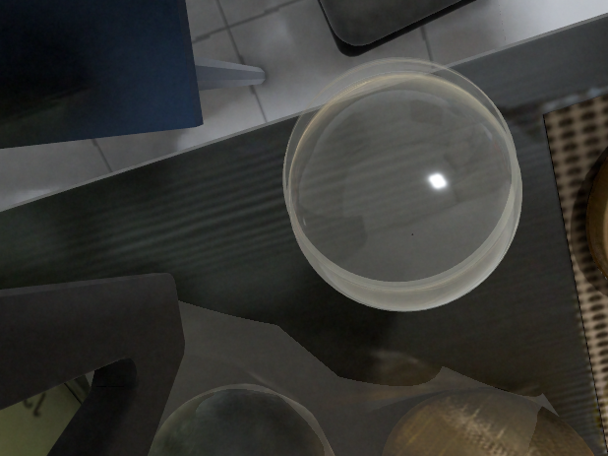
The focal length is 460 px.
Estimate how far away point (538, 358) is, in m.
0.164
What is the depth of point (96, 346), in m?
0.052
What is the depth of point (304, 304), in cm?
15.6
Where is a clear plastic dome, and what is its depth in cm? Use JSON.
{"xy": [352, 218], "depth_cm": 9.7}
